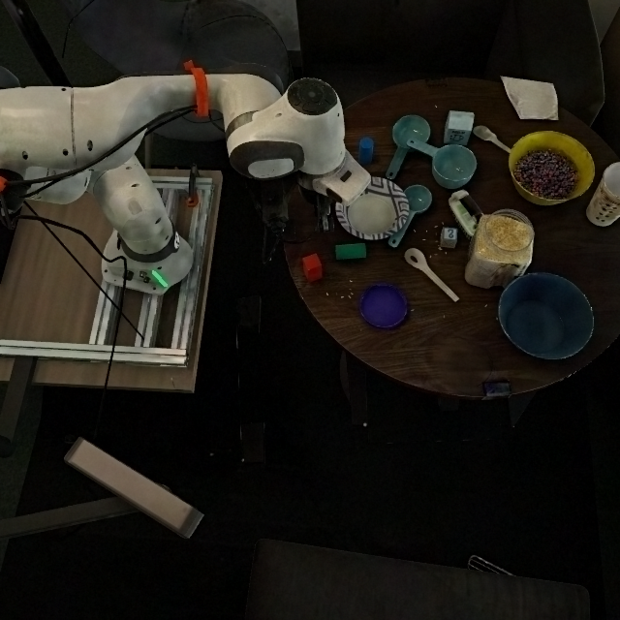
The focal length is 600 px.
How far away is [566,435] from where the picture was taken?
2.157 m

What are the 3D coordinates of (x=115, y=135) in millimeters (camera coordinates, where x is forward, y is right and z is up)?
(806, -259, 233)

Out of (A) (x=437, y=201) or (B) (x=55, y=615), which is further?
(B) (x=55, y=615)

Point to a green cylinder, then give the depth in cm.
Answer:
(358, 253), 123.0 cm

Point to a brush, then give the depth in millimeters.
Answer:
[472, 211], 1216 millimeters

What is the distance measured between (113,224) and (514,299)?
0.785 meters

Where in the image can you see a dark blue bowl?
[536,307]

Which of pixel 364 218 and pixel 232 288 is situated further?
pixel 232 288

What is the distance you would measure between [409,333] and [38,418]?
5.407ft

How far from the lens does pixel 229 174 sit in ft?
8.686

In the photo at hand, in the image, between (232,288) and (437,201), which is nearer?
(437,201)

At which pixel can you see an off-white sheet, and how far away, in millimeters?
(526, 103), 1389 millimeters

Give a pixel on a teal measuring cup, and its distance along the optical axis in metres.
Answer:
(401, 134), 1.360 metres

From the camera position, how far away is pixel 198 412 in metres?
2.238

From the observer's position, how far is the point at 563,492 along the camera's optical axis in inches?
81.95

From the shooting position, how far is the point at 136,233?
3.703ft

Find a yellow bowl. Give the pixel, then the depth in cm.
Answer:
(588, 167), 125.6 cm

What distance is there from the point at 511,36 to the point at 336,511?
5.595 ft

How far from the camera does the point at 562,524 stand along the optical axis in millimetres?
2042

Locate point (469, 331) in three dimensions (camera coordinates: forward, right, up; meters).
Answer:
(1.184, 0.312, -0.043)

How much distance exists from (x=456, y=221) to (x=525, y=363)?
1.082ft

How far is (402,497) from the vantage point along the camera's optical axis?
2094mm

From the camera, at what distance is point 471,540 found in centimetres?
203.3
